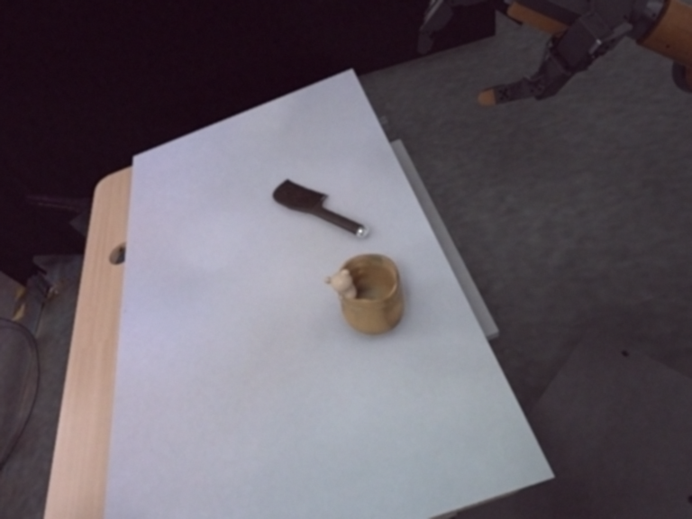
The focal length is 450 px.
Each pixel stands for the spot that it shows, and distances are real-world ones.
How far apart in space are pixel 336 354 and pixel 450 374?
0.471ft

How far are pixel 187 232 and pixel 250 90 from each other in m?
1.195

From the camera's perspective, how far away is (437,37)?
1787mm

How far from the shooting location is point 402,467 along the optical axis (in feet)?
1.575

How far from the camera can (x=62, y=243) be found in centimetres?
169.0

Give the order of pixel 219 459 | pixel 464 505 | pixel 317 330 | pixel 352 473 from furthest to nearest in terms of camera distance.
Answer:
pixel 317 330, pixel 219 459, pixel 352 473, pixel 464 505

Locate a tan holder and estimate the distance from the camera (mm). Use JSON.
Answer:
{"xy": [368, 312], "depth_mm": 539}

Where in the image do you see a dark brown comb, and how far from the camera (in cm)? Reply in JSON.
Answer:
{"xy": [286, 198], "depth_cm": 75.4}

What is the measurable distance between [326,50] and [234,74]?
374mm

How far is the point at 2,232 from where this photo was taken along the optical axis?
163.5cm

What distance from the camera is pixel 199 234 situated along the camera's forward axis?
0.769 meters

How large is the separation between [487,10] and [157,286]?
163.2 cm

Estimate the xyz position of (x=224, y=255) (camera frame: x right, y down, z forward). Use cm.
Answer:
(-19.4, -0.7, 72.6)

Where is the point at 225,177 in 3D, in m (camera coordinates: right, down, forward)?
(-0.223, -0.153, 0.839)

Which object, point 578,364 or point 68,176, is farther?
point 68,176

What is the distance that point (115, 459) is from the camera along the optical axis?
57.4 cm

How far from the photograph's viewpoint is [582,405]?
67.5cm

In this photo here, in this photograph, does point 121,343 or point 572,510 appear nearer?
point 572,510

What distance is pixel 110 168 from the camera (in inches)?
70.65
